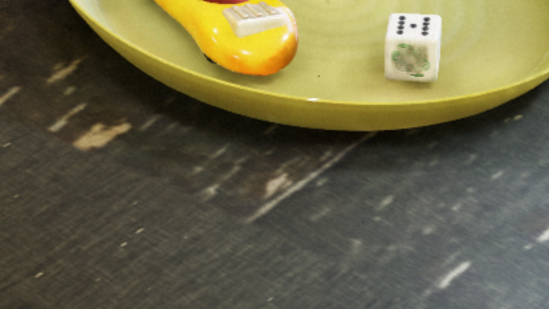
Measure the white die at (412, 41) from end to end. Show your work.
True size ~ 2.1 cm
Opposite edges: (410, 80), (414, 14)
Size in the image = sqrt((414 - 410)**2 + (80 - 14)**2) = 66 px
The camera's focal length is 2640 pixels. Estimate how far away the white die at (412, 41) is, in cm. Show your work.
Distance from the camera = focal length * true size / size in the image = 2640 * 2.1 / 66 = 84.0 cm
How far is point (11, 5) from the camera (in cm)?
85.1
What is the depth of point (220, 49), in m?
0.811
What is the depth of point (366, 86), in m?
0.816
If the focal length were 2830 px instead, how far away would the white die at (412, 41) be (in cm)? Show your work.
Distance from the camera = focal length * true size / size in the image = 2830 * 2.1 / 66 = 90.0 cm
